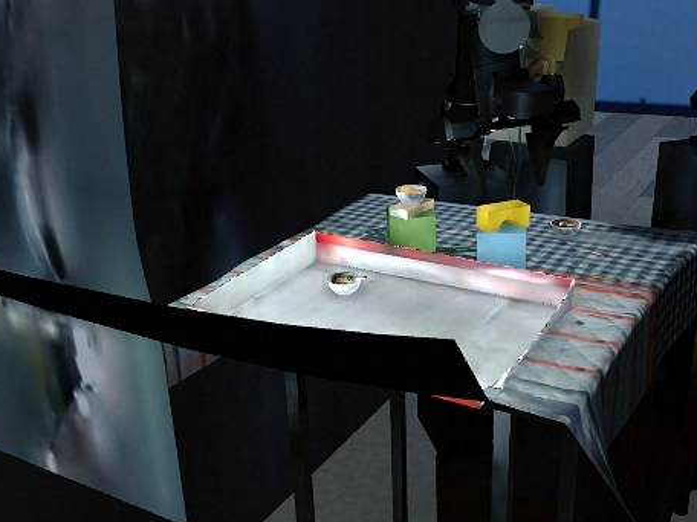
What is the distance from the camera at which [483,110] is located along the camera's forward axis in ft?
3.384

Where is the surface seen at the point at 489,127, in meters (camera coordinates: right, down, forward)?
(0.174, -0.165, 1.035)

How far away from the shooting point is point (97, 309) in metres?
0.407

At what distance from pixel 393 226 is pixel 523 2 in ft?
1.034

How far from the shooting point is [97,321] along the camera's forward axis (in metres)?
0.405

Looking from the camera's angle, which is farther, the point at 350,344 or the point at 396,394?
the point at 396,394

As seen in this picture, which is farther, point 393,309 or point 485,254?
point 485,254

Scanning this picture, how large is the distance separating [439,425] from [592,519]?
1.063ft

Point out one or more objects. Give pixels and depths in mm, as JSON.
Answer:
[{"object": "yellow block", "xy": [514, 211], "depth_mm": 1034}]

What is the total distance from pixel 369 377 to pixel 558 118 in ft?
1.975

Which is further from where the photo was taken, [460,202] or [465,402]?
[460,202]

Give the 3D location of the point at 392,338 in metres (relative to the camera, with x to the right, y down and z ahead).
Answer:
(0.030, 0.054, 0.585)

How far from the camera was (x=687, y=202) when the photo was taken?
159.8 cm

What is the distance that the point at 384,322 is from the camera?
3.039ft

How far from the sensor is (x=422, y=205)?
3.643 feet

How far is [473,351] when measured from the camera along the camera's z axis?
0.854m

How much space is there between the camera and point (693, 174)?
1.570m

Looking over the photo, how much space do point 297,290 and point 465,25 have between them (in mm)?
555
